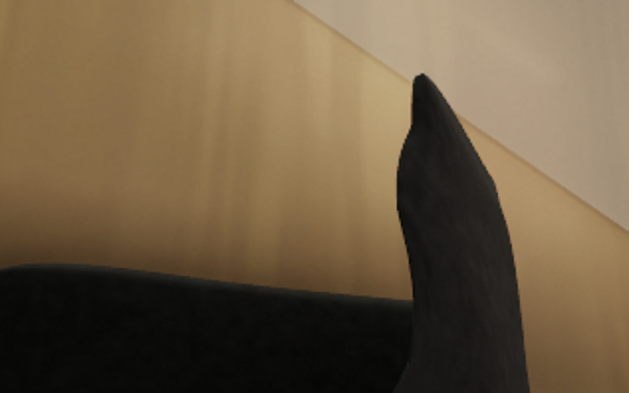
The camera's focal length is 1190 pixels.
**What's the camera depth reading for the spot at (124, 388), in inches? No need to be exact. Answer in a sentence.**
The spot at (124, 388) appears at a camera distance of 11 inches.

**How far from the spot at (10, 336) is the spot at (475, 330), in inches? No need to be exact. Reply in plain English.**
Straight-line distance, the spot at (475, 330) to the spot at (10, 336): 5 inches.

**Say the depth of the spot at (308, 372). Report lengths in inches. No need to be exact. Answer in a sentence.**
From where the picture was taken, the spot at (308, 372) is about 12 inches away.

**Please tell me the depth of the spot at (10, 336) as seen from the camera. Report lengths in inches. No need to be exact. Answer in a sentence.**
In camera coordinates, the spot at (10, 336) has a depth of 11 inches.

